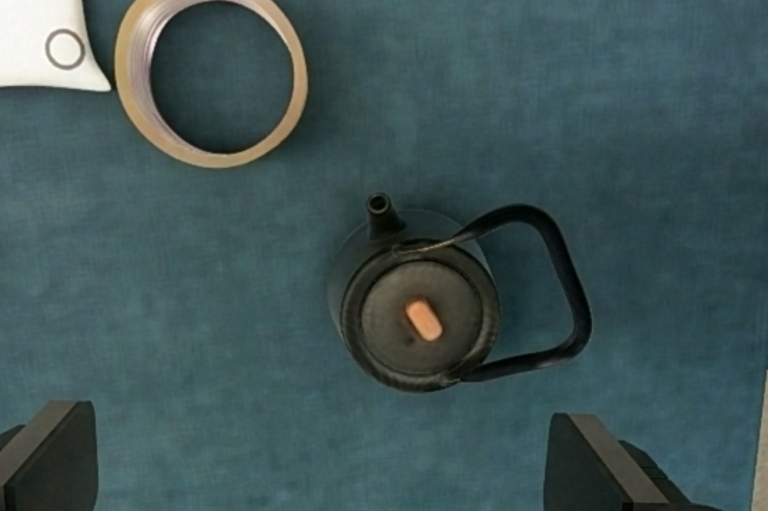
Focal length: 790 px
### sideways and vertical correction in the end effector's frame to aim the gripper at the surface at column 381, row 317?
Right by 0.025 m; down by 0.036 m

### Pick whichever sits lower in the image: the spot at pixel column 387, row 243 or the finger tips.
The finger tips

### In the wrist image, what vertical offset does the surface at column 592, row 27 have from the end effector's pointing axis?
Up by 0.105 m

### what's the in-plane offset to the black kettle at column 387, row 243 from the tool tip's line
Right by 0.028 m; up by 0.000 m

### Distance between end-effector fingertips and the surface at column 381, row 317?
0.235 m

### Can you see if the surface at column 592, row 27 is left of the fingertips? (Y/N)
N

